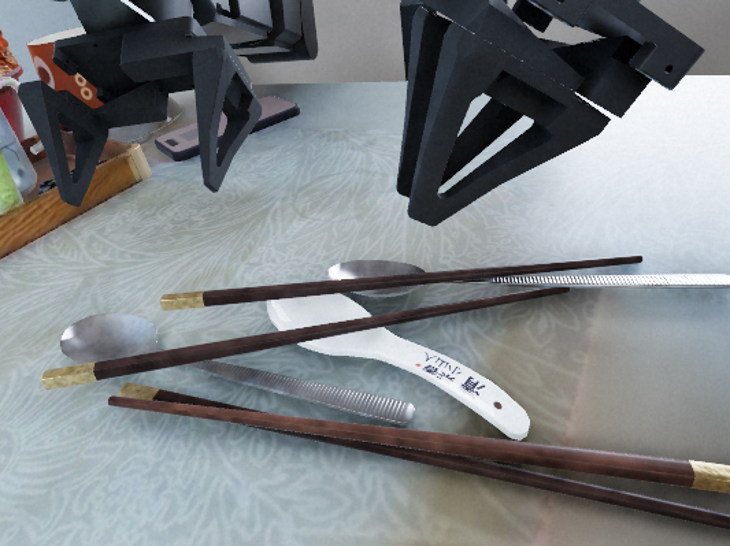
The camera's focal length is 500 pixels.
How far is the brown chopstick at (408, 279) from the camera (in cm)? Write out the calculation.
Real size ≈ 24.9 cm
Edge pixels: (160, 302), (643, 259)
Size in the image = √((643 - 160)² + (302 - 259)²) = 485 px
Distance from the camera = focal length × real size / size in the image = 500 × 24.9 / 485 = 25.7 cm
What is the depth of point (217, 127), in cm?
30.9
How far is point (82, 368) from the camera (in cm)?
21.6
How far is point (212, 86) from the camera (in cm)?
29.7
